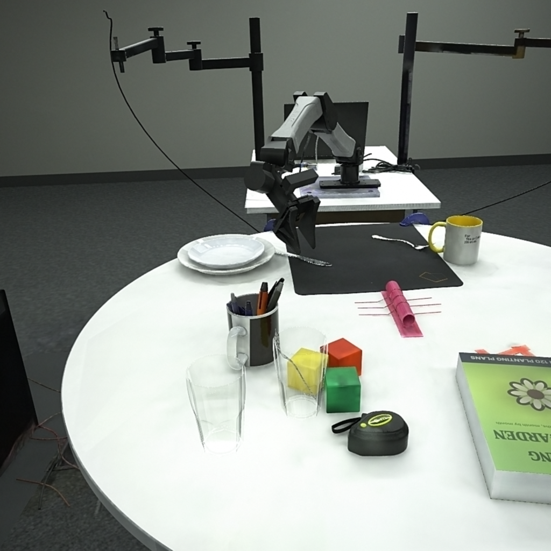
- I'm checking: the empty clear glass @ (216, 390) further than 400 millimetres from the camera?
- yes
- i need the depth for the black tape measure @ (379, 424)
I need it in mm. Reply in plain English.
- The black tape measure @ (379, 424) has a depth from the camera of 731 millimetres.
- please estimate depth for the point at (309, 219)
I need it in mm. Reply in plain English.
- Relative to the camera, the point at (309, 219) sits at a depth of 1338 millimetres.
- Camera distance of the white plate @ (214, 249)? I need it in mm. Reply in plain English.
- Measured from the camera, the white plate @ (214, 249) is 1390 millimetres away.
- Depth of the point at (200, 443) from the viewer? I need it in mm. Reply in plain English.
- Relative to the camera, the point at (200, 443) sits at a depth of 765 millimetres.
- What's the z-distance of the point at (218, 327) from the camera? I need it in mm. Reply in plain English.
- From the viewpoint of this photo, the point at (218, 327) is 1063 millimetres away.
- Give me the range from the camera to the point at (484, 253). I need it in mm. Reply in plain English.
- The picture puts the point at (484, 253) at a depth of 1352 millimetres.
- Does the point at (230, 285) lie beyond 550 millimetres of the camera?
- yes
